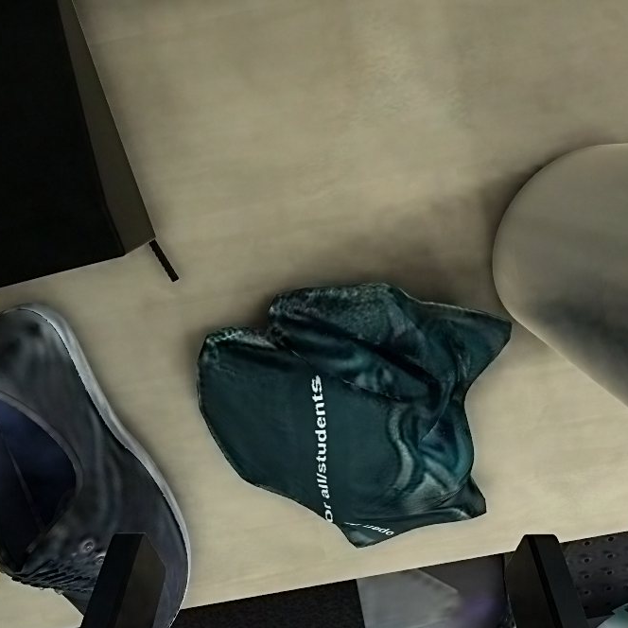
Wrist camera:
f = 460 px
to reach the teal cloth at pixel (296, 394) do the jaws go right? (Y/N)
N

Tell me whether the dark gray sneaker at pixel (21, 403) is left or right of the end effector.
left

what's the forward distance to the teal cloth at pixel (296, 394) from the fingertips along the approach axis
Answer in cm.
9.5 centimeters

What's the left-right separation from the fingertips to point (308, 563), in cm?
left by 2.0 centimeters

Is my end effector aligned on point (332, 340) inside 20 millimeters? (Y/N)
N

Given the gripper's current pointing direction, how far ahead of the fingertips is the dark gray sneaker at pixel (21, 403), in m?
0.076 meters

